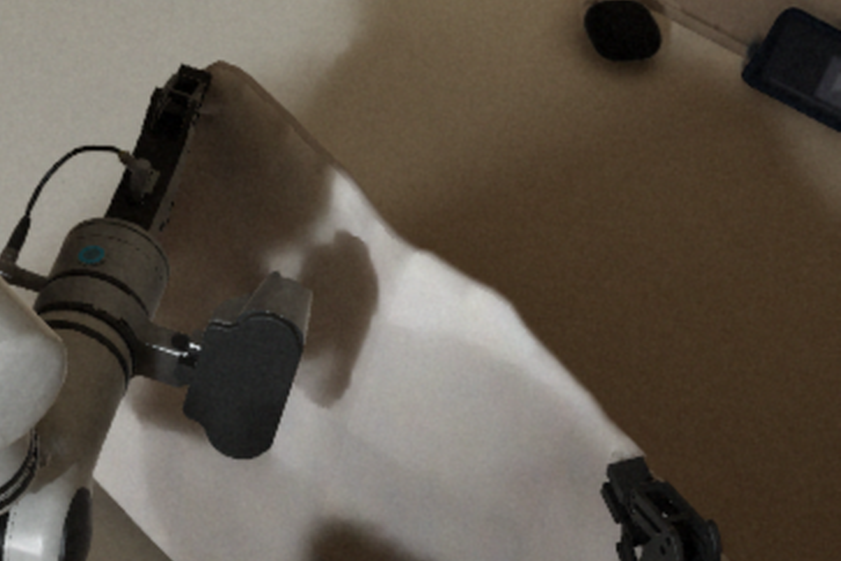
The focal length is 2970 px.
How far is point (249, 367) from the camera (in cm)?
141.3
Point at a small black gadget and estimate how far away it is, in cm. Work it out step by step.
Location: (622, 22)
Endpoints: (586, 30), (659, 30)
Span in pixels = 659 - 586 = 73 px
Real span ≈ 5.5 cm
Depth = focal length * real span / span in pixels = 2970 * 5.5 / 73 = 223.8 cm
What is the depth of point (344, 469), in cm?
159.7
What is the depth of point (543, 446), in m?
1.51
